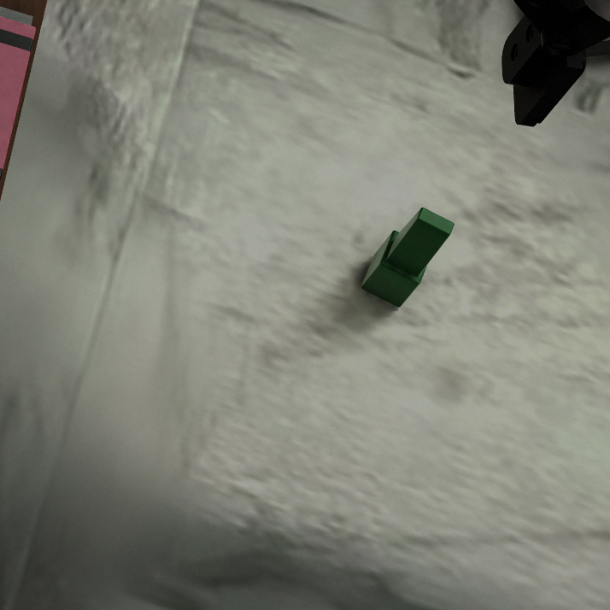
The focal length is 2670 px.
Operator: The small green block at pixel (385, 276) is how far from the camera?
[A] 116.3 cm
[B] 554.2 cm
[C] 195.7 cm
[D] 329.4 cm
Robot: A
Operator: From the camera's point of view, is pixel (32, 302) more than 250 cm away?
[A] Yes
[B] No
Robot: B
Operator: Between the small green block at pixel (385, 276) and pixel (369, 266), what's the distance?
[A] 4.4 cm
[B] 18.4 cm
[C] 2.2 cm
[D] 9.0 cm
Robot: C
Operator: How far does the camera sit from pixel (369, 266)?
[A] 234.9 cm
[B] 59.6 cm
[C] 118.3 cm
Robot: C
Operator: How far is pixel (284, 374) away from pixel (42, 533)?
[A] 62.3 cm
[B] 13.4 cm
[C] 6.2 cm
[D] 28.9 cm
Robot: B
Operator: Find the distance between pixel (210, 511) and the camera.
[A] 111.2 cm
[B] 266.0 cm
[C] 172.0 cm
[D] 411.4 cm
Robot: A
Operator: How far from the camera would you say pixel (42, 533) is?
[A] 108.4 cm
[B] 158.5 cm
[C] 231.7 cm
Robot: A
